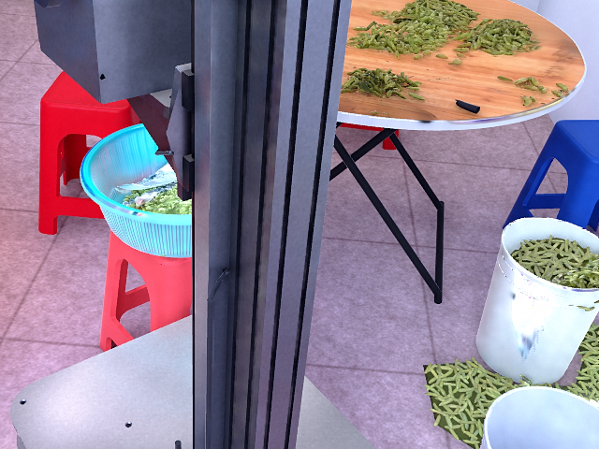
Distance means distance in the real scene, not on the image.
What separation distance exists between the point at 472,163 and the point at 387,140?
35.8 cm

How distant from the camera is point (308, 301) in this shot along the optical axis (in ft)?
3.001

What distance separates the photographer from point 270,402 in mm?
988

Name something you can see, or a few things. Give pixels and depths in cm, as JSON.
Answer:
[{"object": "white plastic bag", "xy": [168, 181], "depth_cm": 172.6}]

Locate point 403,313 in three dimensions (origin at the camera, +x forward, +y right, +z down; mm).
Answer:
(2169, 315, 269)

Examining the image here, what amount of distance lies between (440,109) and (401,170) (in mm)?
1235

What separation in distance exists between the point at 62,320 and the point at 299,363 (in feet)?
4.091

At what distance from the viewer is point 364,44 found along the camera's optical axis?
1881 mm

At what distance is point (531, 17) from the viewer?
2.229 m

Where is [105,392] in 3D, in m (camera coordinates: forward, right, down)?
(1.379, -0.372, 0.322)

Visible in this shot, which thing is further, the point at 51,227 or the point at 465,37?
the point at 51,227

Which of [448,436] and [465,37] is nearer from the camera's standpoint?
[448,436]

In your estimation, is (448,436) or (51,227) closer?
(448,436)

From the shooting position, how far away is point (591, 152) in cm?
215.4

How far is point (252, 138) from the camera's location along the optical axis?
77.0 cm

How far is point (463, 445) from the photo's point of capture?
178.7 centimetres

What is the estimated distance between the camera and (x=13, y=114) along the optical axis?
9.758 ft

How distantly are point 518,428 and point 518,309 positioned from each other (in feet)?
1.176
